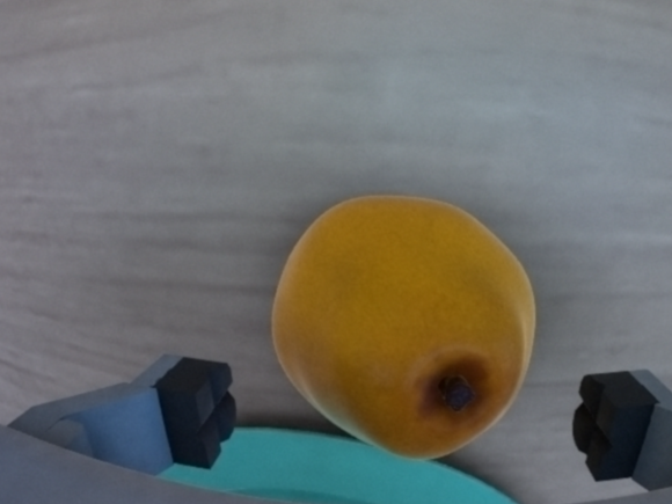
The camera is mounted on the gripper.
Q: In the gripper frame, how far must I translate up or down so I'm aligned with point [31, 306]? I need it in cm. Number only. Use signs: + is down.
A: 1.0
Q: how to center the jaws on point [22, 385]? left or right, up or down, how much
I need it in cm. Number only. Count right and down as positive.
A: (-19.9, 5.6)
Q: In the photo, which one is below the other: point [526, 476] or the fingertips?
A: point [526, 476]
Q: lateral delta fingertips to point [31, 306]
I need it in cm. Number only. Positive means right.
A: -17.4
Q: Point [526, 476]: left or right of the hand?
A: right
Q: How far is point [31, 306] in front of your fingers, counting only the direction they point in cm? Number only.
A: 6.3
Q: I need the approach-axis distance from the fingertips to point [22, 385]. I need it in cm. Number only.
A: 6.3
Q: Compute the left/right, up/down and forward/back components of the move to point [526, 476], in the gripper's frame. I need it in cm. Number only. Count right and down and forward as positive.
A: (5.2, 8.2, 6.6)
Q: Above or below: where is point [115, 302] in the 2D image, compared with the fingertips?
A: above
